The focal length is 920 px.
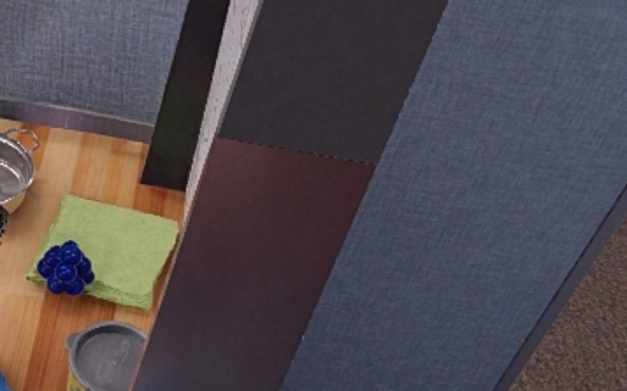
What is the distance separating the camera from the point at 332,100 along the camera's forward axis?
0.37m

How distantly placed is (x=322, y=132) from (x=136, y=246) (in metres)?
0.43

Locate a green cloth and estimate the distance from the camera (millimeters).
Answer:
[132,269], 756 millimeters

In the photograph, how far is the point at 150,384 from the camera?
500 mm

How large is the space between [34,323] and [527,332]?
0.67 m

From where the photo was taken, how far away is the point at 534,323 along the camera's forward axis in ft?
3.79

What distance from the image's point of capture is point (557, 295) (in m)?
1.12

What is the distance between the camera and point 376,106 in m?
0.37

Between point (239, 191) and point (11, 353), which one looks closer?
point (239, 191)

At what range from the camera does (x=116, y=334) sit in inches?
25.97

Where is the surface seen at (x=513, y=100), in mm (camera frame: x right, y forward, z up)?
(191, 938, 91)

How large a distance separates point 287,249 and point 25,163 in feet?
1.46

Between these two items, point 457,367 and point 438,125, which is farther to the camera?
point 457,367

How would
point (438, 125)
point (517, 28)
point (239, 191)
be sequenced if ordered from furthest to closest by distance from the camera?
point (438, 125) > point (517, 28) > point (239, 191)

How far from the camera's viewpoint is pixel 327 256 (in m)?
0.43

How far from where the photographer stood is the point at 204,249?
1.399 feet

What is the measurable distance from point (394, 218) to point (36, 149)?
0.41 m

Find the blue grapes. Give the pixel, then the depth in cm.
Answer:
(69,262), 70.7 cm

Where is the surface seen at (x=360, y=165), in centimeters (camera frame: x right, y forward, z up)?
(1.9, 39.3, 1.2)
